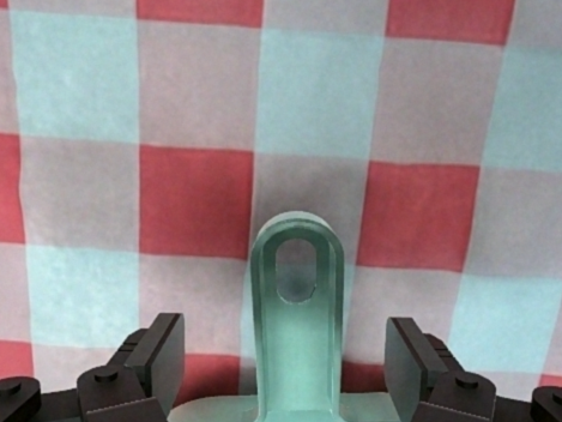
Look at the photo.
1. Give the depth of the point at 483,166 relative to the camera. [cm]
17.6 cm.
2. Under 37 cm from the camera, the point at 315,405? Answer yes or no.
Yes.
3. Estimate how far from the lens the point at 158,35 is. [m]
0.163 m.
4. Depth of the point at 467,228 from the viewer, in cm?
18.1 cm.
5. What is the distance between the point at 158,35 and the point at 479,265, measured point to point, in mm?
138 mm.
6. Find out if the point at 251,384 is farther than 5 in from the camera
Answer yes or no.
Yes.
